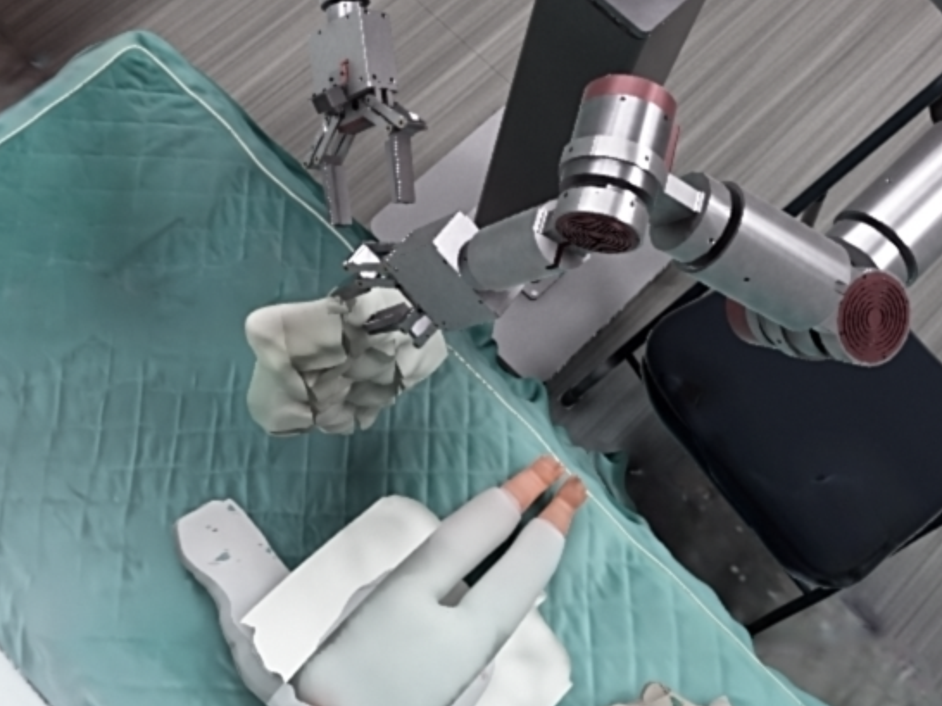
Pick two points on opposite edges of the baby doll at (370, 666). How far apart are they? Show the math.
Physical size ≈ 33.8 cm
Opposite edges: (235, 663), (569, 672)
Size in pixels = √((569 - 235)² + (672 - 663)²) = 334 px
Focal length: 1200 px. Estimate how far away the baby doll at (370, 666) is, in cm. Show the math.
Depth = focal length · physical size / size in pixels = 1200 · 33.8 / 334 = 121.4 cm
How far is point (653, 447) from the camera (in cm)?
205.5
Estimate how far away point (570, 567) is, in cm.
133.1
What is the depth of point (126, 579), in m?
1.285
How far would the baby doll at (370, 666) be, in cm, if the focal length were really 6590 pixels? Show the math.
Depth = focal length · physical size / size in pixels = 6590 · 33.8 / 334 = 666.9 cm
